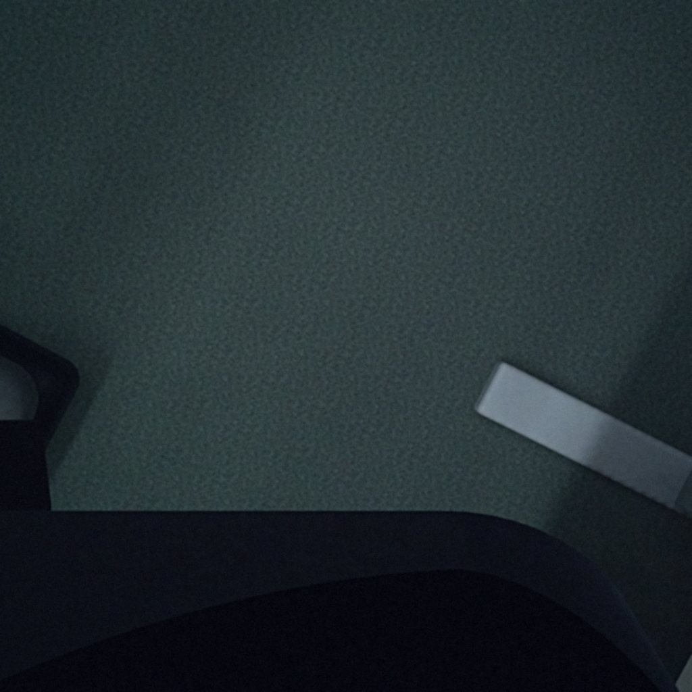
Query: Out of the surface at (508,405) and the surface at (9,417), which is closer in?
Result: surface at (9,417)
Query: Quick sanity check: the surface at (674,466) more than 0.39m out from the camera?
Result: yep
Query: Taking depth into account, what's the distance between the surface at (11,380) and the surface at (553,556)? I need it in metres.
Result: 0.723
